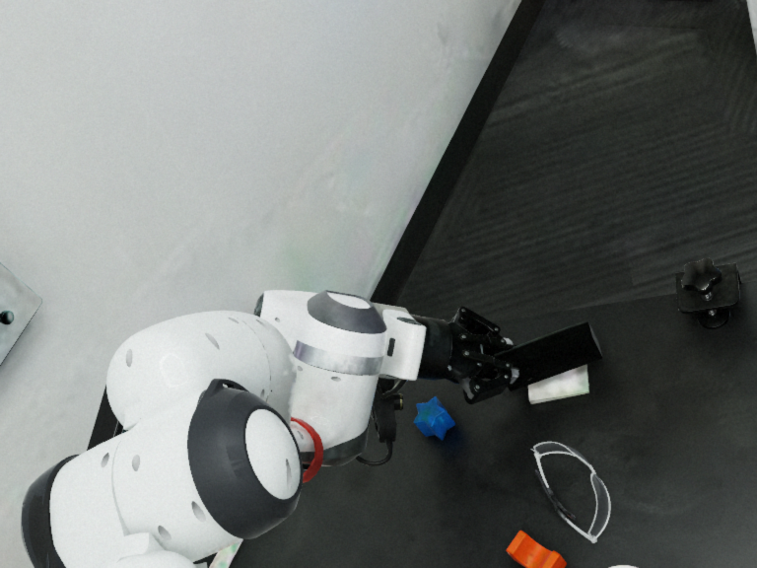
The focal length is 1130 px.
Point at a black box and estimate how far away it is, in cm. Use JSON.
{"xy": [569, 342], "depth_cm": 138.8}
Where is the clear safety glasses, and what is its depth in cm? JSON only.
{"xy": [605, 506], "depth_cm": 131.1}
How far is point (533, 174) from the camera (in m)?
2.818
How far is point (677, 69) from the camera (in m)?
2.857
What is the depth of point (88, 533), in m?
0.805
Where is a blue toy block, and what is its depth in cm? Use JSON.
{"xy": [434, 411], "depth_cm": 144.3}
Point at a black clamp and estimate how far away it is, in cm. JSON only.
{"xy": [704, 294], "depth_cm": 135.6}
